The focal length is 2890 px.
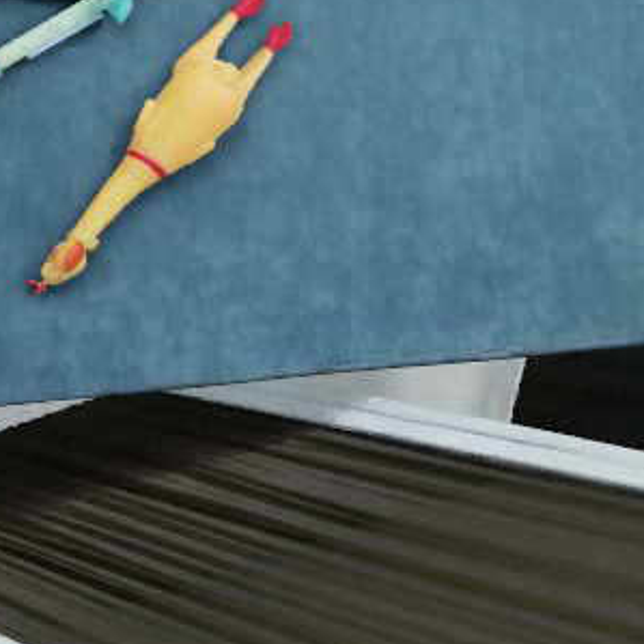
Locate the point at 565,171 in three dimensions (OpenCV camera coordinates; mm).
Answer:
(234, -145, 2793)

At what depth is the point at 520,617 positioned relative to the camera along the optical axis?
201.1 centimetres

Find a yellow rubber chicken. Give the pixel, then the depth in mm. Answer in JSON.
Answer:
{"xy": [162, 121], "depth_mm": 2567}

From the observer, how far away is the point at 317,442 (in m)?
2.734

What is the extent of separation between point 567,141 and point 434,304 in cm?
21.0

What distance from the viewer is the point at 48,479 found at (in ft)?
9.483

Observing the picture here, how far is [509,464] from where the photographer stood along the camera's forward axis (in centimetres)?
245.6

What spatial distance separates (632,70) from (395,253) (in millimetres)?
308

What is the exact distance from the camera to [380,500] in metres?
2.444

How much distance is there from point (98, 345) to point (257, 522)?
0.242 meters

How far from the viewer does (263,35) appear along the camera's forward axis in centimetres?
265.4

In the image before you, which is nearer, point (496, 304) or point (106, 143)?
point (106, 143)

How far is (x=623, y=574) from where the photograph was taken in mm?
2049

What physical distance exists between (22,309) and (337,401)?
390 mm

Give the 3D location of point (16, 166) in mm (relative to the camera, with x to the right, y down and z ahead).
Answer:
(-271, -138, 2561)

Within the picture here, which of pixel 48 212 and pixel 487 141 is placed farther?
pixel 487 141

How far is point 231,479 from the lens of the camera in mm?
2671
